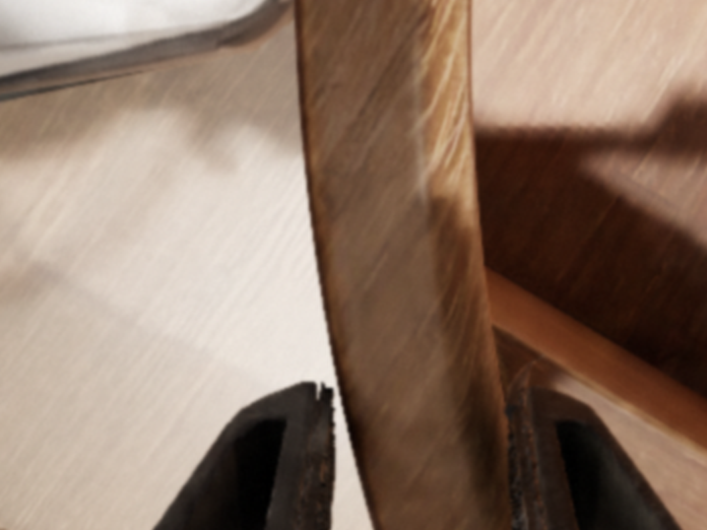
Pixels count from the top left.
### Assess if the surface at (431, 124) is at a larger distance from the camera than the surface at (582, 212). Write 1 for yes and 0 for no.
0

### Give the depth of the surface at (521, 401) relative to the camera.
approx. 119 mm

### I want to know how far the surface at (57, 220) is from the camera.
approx. 714 mm

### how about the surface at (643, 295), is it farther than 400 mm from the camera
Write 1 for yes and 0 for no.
0

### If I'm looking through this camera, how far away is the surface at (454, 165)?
approx. 122 mm

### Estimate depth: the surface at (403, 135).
approx. 120 mm

